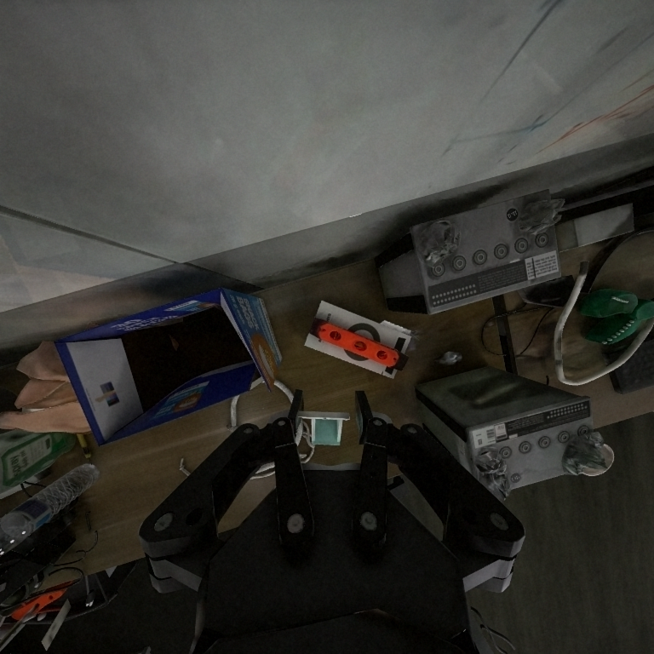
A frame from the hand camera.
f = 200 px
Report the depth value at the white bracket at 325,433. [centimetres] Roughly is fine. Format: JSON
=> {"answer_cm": 28}
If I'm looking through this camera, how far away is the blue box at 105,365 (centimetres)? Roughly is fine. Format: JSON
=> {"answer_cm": 31}
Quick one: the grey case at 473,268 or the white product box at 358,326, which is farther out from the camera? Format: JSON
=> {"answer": "white product box"}
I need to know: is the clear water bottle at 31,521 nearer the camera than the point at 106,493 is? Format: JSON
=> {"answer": true}
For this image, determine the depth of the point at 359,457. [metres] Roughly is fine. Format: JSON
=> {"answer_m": 0.57}
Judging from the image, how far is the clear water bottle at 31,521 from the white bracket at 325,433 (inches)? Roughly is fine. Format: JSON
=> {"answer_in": 25}
